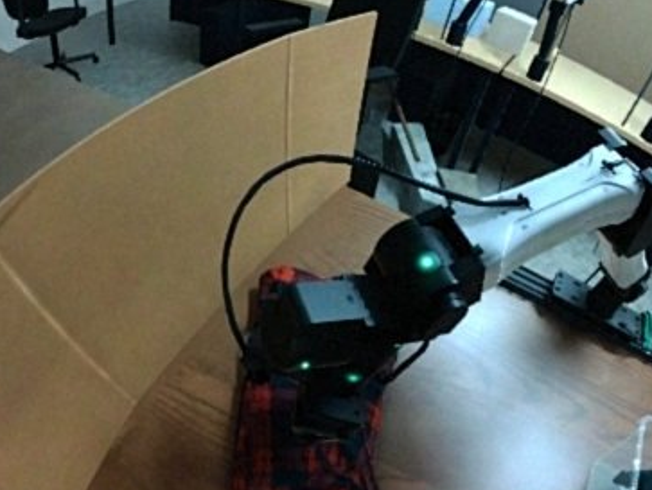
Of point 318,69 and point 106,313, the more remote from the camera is point 318,69.
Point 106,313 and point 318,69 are 412 millimetres apart.
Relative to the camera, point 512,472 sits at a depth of 477 millimetres.
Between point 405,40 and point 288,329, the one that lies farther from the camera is point 405,40.
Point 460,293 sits 293 millimetres from the camera.
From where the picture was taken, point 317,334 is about 297 millimetres away.
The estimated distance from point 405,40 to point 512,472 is 1441 millimetres.
